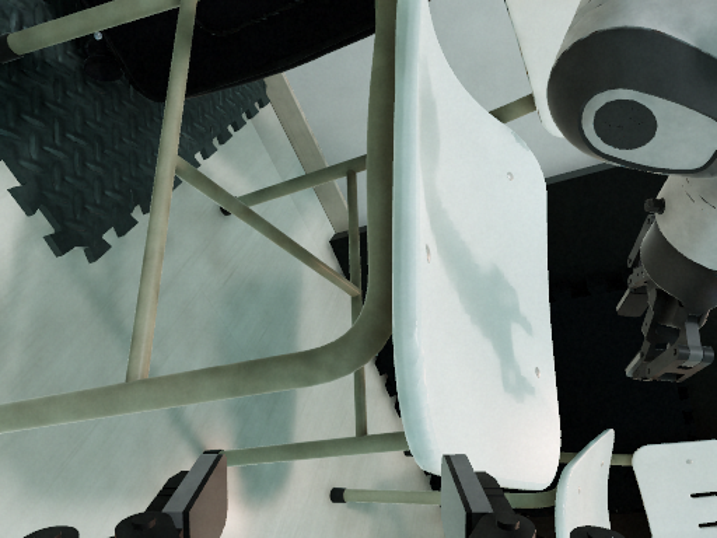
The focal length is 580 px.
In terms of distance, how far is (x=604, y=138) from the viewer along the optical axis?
32.7 cm

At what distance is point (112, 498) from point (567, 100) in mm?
597

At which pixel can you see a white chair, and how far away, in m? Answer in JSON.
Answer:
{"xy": [485, 194], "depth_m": 0.642}

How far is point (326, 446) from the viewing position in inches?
26.85

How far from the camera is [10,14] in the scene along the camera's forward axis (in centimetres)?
62.8

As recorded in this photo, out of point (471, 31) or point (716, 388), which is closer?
point (471, 31)

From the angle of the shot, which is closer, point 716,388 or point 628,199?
point 628,199

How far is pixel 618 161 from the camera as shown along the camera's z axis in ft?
1.087

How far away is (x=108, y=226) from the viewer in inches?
27.14

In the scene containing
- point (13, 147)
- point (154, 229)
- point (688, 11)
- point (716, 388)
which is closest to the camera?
point (688, 11)

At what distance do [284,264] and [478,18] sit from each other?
20.67 inches

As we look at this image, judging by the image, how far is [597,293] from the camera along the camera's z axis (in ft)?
3.452

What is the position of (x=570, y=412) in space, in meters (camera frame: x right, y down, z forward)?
(0.435, 0.294, 1.197)

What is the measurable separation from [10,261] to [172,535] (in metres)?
0.555

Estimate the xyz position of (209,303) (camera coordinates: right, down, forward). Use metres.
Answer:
(-0.214, 0.049, 0.840)

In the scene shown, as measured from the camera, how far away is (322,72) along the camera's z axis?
1.070 metres

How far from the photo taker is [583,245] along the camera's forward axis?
1057 mm

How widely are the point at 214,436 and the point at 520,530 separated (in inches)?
28.57
